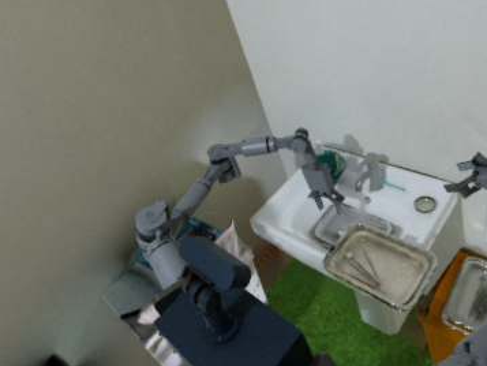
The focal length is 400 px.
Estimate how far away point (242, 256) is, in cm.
145.4
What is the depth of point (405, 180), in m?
1.528
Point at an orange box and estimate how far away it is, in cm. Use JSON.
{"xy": [427, 310], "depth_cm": 142.8}
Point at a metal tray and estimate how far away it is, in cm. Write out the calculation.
Pixel: (394, 266)
Edge pixels: (341, 247), (418, 285)
Apparent size = sqrt((418 - 341)^2 + (285 - 247)^2) = 86 px
Real size: about 25.7 cm
Depth = focal length * real size / apparent size = 400 * 25.7 / 86 = 119.5 cm
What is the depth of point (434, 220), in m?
1.318
